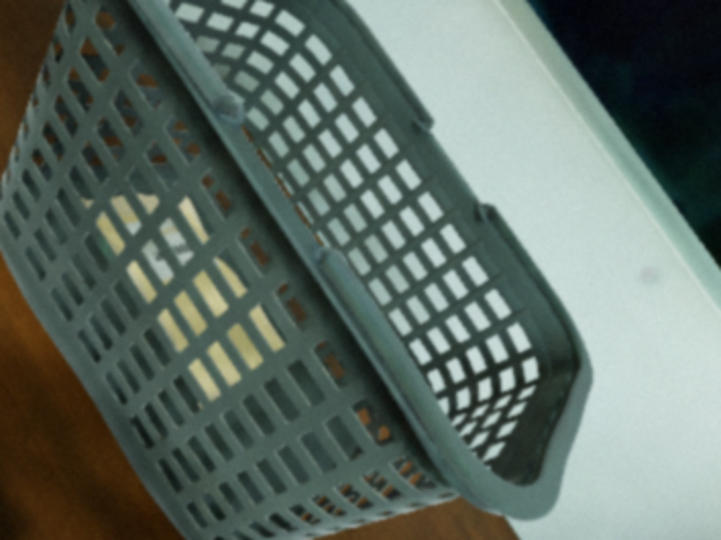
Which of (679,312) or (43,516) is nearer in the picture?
(43,516)

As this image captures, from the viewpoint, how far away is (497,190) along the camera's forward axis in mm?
710

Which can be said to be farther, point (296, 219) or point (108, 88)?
point (108, 88)

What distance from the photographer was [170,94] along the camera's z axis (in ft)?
1.038

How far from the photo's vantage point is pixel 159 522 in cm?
43.4

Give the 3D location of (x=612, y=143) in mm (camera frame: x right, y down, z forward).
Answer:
(289, -144, 670)

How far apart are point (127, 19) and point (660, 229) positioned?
58.0 cm

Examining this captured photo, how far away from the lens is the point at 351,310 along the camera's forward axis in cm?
27.1

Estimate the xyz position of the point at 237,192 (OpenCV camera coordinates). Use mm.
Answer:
(-64, -40, 307)

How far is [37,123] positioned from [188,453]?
0.234 m

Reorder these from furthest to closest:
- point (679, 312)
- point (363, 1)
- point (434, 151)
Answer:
point (363, 1), point (679, 312), point (434, 151)

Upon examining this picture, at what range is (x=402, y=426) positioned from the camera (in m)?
0.286

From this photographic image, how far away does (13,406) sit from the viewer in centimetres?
40.9

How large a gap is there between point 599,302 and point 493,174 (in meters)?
0.198

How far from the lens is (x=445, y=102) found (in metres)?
0.723

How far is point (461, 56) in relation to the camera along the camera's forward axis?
2.313 ft

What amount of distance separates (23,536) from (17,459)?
5.2 centimetres
